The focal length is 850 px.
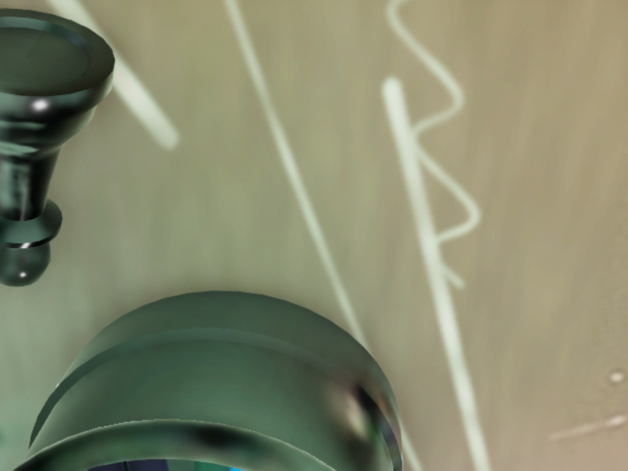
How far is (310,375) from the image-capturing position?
129mm

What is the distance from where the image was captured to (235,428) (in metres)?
0.110

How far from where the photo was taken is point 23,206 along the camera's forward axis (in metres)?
0.122

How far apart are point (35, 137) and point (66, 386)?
44 mm

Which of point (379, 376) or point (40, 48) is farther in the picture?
point (379, 376)

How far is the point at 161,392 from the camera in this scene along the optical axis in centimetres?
11.8

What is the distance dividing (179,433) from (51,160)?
42 millimetres

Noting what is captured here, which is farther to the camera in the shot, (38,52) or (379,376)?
(379,376)

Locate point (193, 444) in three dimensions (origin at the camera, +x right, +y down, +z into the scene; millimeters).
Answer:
(-15, 26, 107)

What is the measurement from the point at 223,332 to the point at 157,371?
1.2 cm

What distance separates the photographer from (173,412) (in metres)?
0.114

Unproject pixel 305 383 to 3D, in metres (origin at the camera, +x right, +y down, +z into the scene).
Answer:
(-0.001, 0.022, 0.127)

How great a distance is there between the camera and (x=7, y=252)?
12.7 cm

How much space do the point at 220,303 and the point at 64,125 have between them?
0.133ft

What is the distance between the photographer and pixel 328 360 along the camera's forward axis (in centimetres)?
13.2

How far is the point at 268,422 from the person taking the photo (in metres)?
0.116

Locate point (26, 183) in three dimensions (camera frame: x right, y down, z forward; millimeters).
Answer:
(-40, -7, 118)

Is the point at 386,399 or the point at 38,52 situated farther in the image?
the point at 386,399

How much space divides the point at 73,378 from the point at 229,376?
2.8 centimetres

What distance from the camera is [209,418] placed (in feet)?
0.372
